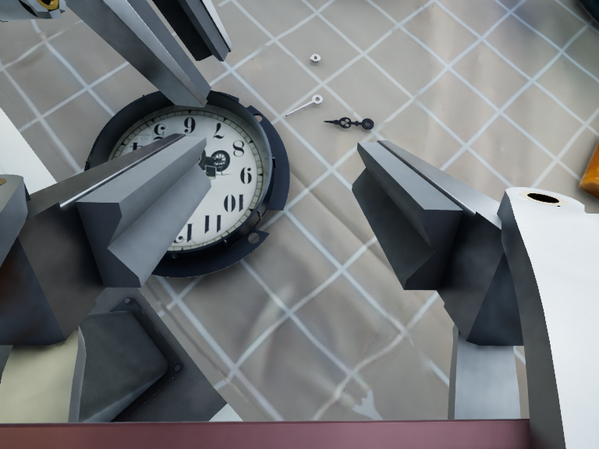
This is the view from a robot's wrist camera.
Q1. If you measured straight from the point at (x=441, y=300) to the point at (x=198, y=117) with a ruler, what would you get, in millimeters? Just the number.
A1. 193

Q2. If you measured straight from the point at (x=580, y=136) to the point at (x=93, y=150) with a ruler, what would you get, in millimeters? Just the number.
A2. 333

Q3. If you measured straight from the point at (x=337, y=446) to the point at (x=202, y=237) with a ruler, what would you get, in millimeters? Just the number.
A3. 161

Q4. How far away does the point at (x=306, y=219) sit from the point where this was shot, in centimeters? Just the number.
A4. 19.3

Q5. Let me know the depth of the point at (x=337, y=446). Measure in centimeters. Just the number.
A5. 1.8

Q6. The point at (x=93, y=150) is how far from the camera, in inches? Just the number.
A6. 6.5

